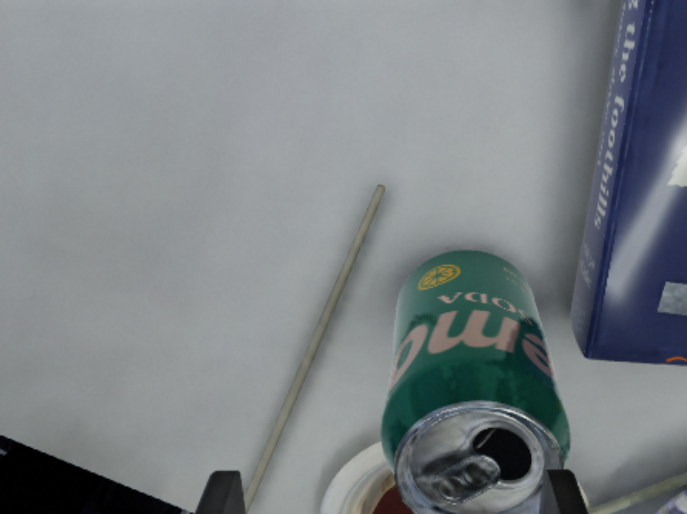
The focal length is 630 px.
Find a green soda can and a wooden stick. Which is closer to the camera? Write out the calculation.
Green soda can: at (484, 345), depth ≈ 20.7 cm
Wooden stick: at (310, 354), depth ≈ 31.7 cm
Depths: 20.7 < 31.7
Closer: green soda can
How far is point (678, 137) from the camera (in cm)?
22.5
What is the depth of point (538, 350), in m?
0.23
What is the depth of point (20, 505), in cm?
44.6
